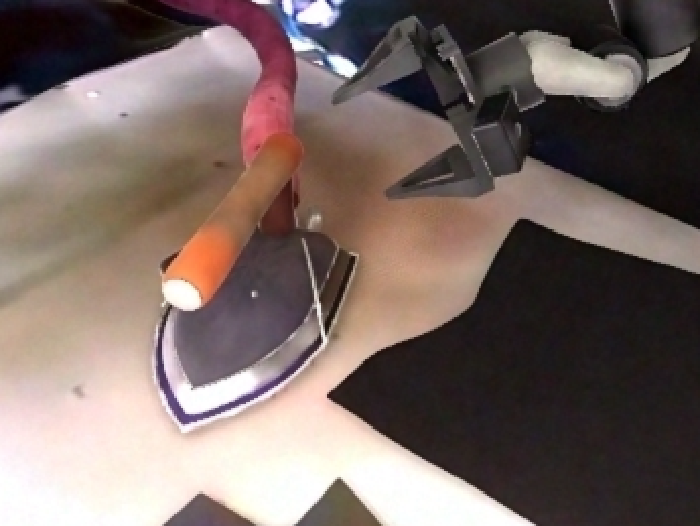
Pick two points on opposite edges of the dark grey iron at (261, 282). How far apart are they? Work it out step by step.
Real size ≈ 21.5 cm
Edge pixels: (162, 401), (320, 213)
Apparent size = sqrt((320 - 162)^2 + (401 - 213)^2) = 246 px
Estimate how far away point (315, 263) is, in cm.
62.9
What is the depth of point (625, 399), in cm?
58.1
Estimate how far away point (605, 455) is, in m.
0.538
